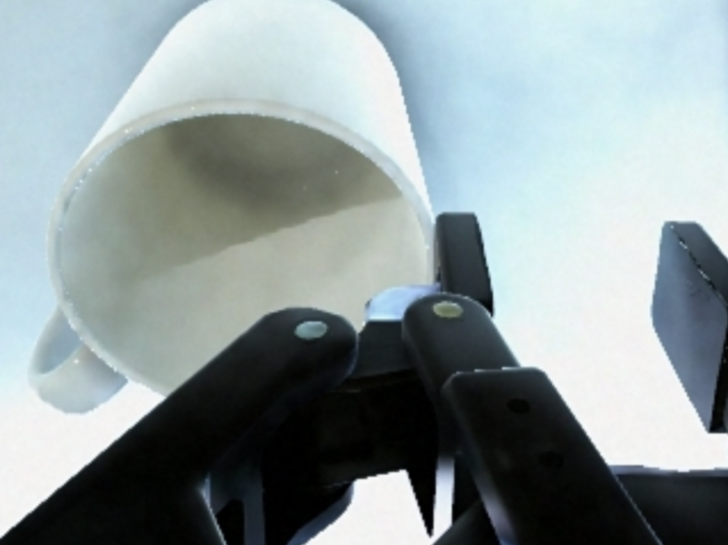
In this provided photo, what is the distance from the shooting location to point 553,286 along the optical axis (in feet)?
1.156

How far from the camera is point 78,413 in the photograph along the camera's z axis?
255 millimetres

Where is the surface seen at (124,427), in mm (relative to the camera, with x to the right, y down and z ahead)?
(-99, 64, 397)

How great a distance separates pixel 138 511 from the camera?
8.9 cm

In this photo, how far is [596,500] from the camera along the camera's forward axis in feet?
0.273

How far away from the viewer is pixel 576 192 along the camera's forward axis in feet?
1.070

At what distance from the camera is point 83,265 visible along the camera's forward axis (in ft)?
0.765

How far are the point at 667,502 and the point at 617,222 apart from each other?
0.253m

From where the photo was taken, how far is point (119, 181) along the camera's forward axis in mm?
257

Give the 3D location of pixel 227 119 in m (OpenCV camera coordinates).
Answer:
(-0.045, -0.050, 0.300)

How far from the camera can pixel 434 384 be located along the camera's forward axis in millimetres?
110

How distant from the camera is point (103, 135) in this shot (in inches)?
7.97

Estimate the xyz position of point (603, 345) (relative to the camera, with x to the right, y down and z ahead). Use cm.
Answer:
(9.8, 2.9, 37.1)

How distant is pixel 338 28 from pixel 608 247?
0.146 metres
